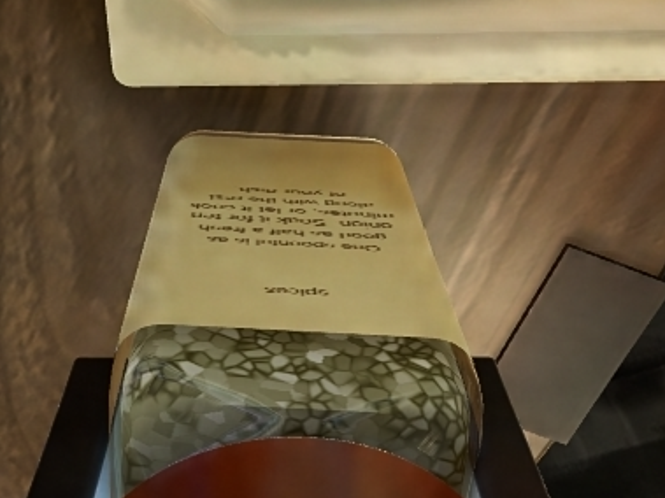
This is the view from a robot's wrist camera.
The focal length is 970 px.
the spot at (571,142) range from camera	20.7 centimetres.
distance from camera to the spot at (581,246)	21.9 centimetres.
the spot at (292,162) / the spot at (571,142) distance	7.4 centimetres.
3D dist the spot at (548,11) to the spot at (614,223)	8.3 centimetres.
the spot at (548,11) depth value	14.5 centimetres.
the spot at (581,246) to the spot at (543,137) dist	2.8 centimetres.
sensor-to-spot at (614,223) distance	21.6 centimetres.
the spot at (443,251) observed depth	21.8 centimetres.
